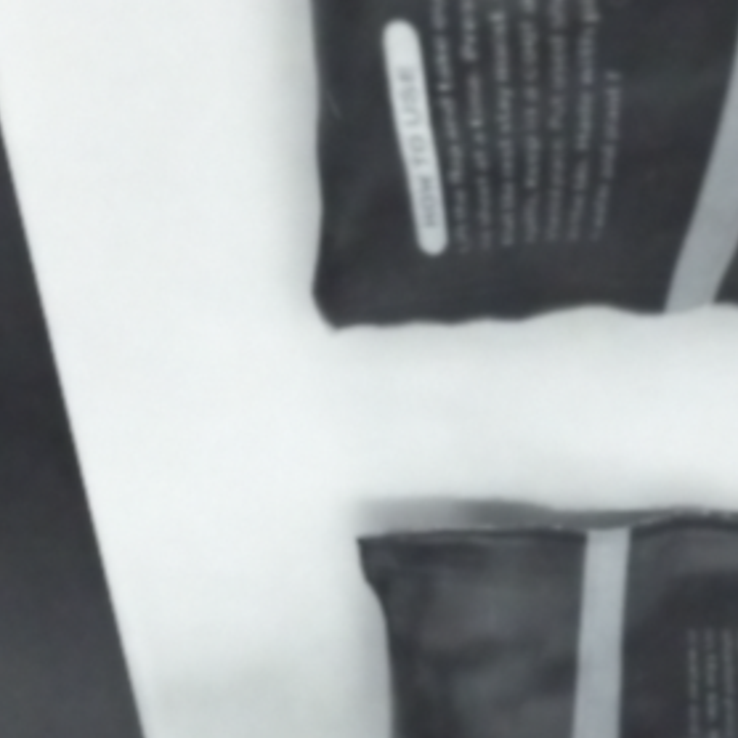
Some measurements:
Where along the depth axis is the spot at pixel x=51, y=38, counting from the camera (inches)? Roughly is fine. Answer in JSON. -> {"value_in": 5}
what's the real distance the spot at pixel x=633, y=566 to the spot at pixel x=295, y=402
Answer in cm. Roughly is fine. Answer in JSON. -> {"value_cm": 6}
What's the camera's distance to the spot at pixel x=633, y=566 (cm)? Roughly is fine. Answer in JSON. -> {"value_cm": 13}
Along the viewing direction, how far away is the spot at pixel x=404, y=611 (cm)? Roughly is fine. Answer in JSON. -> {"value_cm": 13}
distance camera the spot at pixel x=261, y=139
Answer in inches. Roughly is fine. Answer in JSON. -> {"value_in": 5}
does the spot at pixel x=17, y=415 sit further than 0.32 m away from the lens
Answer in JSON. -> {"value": true}
